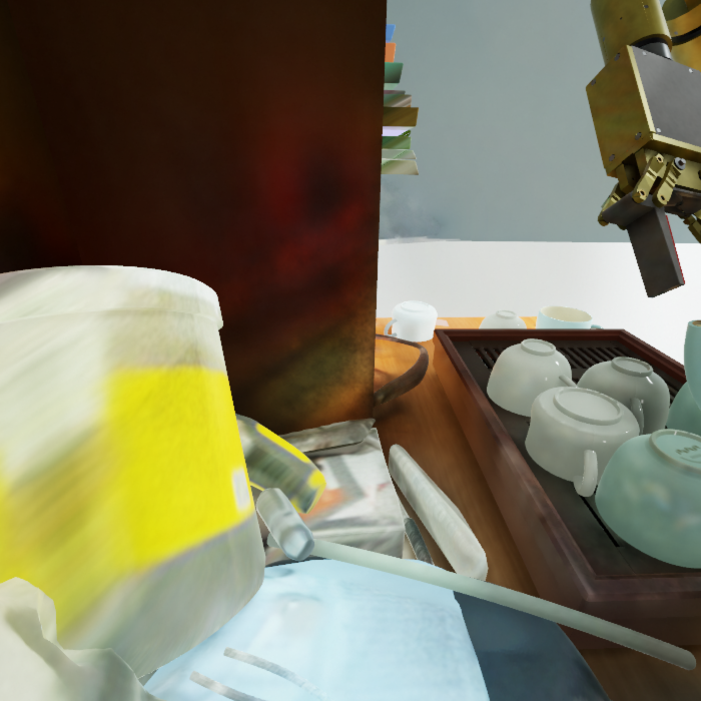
> Where along the depth axis is the whitish elongated slab near (430, 505), counting from the camera? Reply in plain English.
It's 255mm away.
> Give an estimate of the distance between the dark curved band near (395, 391) and the long thin rod near (427, 573). Reply in plain English.
Looks like 215mm.
> Pick the farther one: the dark curved band near (395, 391) or pixel (544, 378). Reply in plain English.
My answer is the dark curved band near (395, 391).
> I'd like to know how much farther pixel (624, 485) is than pixel (526, 621) from where the camera is. Reply in plain English.
The gap is 39mm.
> How far does the camera sit from the long thin rod near (427, 573)? Reply in plain English.
Depth: 176mm.
> Is pixel (404, 516) further back in the scene than pixel (450, 606)?
yes
> If I'm looking through this camera, how far away is the white teacup near (558, 418)? Reply in plain English.
Its depth is about 247mm.
> depth from camera for pixel (631, 37)
Reply in plain English.
Around 350mm.
